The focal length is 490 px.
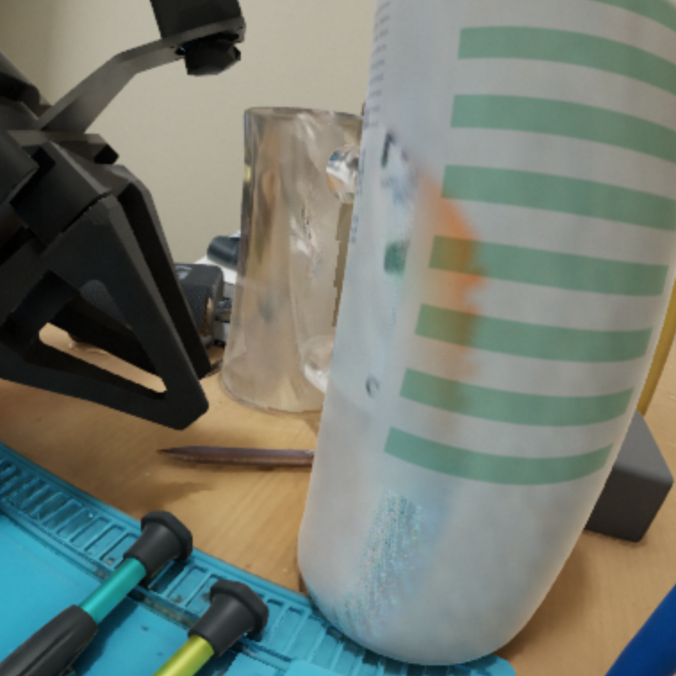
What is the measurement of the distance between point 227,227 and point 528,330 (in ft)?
5.957

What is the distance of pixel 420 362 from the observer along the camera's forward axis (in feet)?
0.309

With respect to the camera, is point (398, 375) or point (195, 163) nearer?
point (398, 375)

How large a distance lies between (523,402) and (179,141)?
1934 millimetres

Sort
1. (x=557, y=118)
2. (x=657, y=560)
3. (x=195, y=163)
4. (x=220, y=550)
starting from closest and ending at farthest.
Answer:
(x=557, y=118), (x=220, y=550), (x=657, y=560), (x=195, y=163)

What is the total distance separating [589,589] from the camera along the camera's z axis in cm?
15.2

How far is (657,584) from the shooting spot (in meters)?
0.155

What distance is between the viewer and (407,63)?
8.6 centimetres

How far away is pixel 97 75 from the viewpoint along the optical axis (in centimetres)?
11.6

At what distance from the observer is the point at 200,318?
0.860 ft

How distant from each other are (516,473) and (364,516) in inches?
1.41

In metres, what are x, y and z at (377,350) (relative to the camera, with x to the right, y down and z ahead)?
(0.008, 0.003, 0.102)

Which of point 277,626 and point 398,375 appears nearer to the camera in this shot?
point 398,375

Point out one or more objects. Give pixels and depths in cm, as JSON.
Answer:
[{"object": "white plastic bottle", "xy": [439, 375], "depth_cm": 9.2}]

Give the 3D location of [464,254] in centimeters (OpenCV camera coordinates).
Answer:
(2.3, -1.5, 8.5)

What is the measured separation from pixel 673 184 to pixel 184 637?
0.155m

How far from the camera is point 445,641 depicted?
10.5cm

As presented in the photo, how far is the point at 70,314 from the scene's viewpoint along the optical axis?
0.561ft
